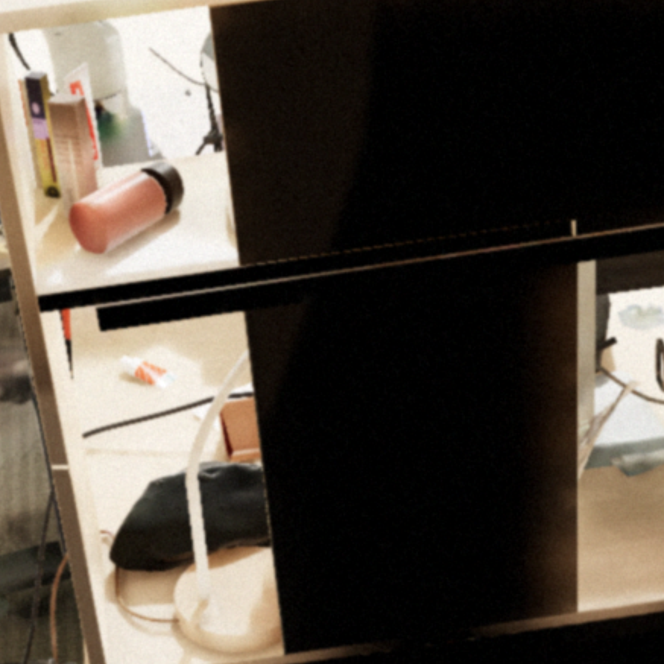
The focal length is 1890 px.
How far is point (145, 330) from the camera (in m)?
2.591
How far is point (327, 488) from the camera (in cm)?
187.7
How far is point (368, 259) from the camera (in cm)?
173.1
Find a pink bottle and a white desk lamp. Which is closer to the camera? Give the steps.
Pink bottle: at (161, 181), depth ≈ 179.9 cm
White desk lamp: at (211, 596), depth ≈ 204.6 cm
Compare the depths: 179.9 < 204.6
Answer: pink bottle
